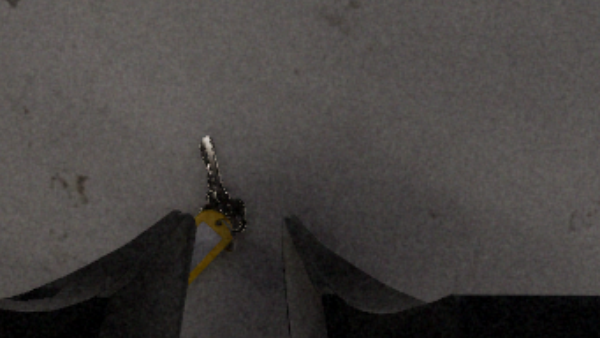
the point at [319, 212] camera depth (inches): 8.2
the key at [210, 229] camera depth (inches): 7.6
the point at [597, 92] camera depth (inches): 9.0
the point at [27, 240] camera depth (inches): 7.2
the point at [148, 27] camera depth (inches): 7.4
